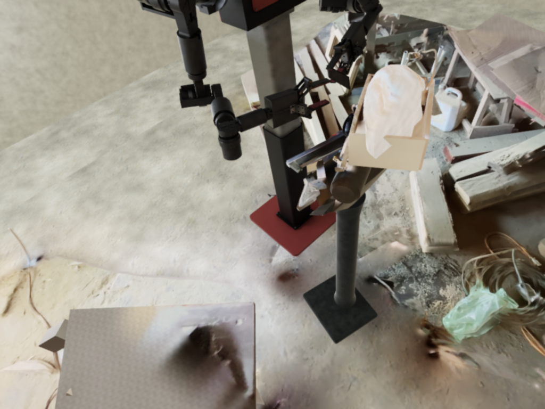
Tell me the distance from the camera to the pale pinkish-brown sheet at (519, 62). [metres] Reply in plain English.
Somewhere near 2.12m.
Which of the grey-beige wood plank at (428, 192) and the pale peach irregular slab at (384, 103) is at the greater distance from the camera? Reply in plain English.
That's the grey-beige wood plank.
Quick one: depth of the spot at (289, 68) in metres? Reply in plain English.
Somewhere near 1.48m.
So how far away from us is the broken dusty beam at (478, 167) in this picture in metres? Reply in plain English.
Somewhere near 2.20m.
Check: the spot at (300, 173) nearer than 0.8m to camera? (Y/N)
N
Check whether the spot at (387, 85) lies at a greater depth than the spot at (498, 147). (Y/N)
N
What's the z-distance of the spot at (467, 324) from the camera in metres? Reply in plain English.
About 1.69m from the camera.
